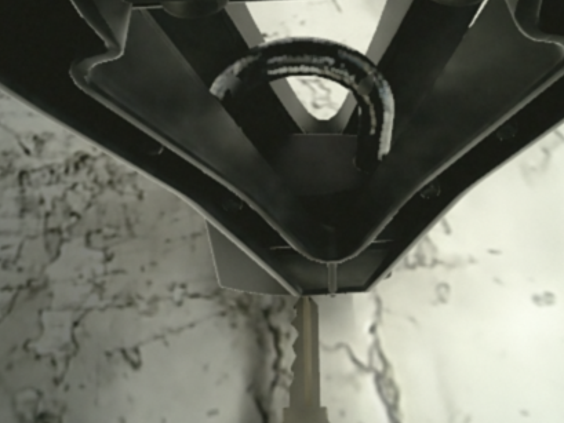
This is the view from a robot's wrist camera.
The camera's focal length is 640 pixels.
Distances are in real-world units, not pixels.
Question: dist point (x=195, y=157) to point (x=269, y=44)?
Answer: Estimated: 2.2 cm.

Question: dist point (x=18, y=254) to point (x=108, y=401)?
Answer: Estimated: 4.0 cm.

Question: dist point (x=117, y=143) to point (x=111, y=302)?
Answer: Estimated: 7.5 cm.

